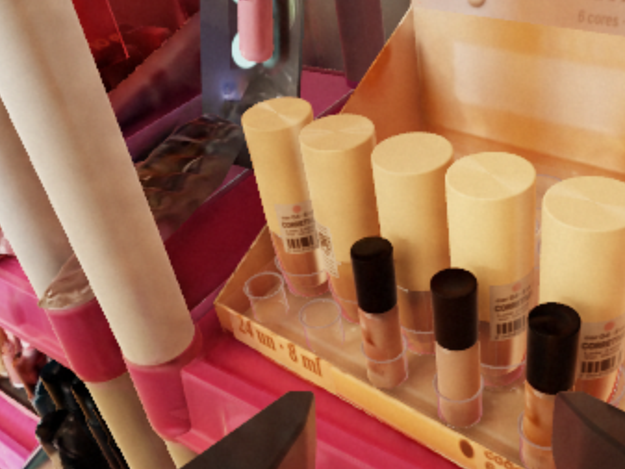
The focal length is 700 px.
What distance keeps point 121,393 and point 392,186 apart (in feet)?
0.715

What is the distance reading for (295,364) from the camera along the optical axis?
278 millimetres

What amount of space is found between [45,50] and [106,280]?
0.287 ft

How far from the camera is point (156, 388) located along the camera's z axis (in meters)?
0.296

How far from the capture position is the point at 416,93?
371 millimetres

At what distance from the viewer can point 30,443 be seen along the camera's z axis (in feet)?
2.265

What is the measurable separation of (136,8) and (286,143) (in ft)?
1.063

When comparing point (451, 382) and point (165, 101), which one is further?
point (165, 101)

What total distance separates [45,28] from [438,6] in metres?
0.194

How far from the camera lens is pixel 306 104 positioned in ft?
0.895

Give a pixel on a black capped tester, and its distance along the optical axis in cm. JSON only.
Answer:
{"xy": [390, 347], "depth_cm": 25.1}

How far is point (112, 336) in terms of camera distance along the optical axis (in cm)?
35.3

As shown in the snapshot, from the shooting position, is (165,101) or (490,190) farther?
(165,101)

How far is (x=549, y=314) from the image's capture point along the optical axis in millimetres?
194

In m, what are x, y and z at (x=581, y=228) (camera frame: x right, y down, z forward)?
(0.073, -0.001, 0.184)

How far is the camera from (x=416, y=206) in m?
0.228

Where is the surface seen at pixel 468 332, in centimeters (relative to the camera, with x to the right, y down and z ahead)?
(4.9, 3.1, 21.6)

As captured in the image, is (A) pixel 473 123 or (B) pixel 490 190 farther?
(A) pixel 473 123
